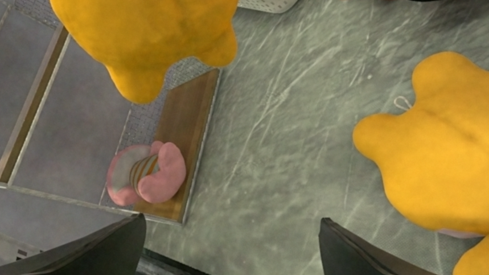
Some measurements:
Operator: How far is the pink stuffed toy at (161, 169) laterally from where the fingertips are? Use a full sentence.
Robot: The lateral move that lines the hand up with the pink stuffed toy at (161, 169) is 13.3 cm to the left.
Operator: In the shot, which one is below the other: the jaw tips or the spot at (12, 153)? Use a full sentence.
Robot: The jaw tips appear below the spot at (12, 153) in the shot.
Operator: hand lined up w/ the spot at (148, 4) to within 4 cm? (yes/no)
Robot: No.
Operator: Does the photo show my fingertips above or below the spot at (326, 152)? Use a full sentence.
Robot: The fingertips appear below the spot at (326, 152) in the photo.
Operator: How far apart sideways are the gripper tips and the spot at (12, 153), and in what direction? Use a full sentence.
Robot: Relative to the jaws, the side-to-side position of the spot at (12, 153) is 27.1 cm to the left.
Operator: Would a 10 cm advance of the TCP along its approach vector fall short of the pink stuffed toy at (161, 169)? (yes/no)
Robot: Yes.
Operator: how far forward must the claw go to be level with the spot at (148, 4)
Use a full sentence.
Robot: Projected onto the approach axis, the distance from the fingertips to the spot at (148, 4) comes to 8.9 cm.
